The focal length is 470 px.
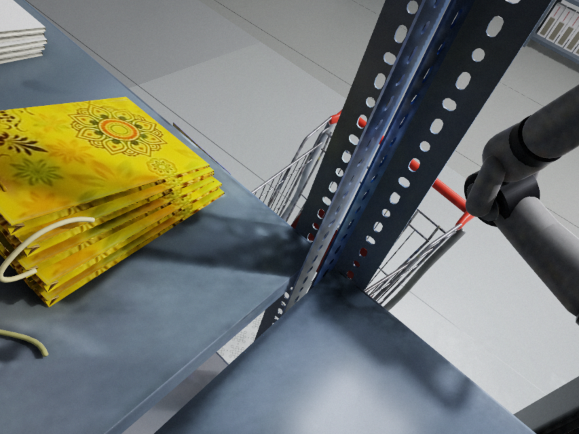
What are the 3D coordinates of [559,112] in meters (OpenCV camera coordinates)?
(0.293, -0.114, 0.517)

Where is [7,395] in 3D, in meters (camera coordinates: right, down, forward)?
(-0.199, 0.126, 0.324)

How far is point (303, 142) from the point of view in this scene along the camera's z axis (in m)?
1.221

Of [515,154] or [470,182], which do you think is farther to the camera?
[470,182]

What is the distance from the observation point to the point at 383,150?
34.5 cm

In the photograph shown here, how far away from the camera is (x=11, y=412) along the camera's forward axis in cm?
31.7

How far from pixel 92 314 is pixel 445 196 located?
3.145 feet

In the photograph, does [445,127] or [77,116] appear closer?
[445,127]

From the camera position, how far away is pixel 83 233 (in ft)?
1.255

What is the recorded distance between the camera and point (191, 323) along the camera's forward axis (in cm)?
39.4

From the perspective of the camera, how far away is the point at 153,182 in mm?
435

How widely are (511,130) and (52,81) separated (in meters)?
0.572

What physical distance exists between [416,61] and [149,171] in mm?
256

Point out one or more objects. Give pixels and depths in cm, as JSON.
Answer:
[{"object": "yellow floral bag", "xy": [30, 176], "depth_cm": 36.9}, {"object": "shopping cart", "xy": [443, 187], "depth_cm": 115.7}]

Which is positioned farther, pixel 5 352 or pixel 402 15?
pixel 5 352

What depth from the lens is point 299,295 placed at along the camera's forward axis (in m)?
0.521

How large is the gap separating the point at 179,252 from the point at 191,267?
0.78 inches

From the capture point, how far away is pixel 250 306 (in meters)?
0.419
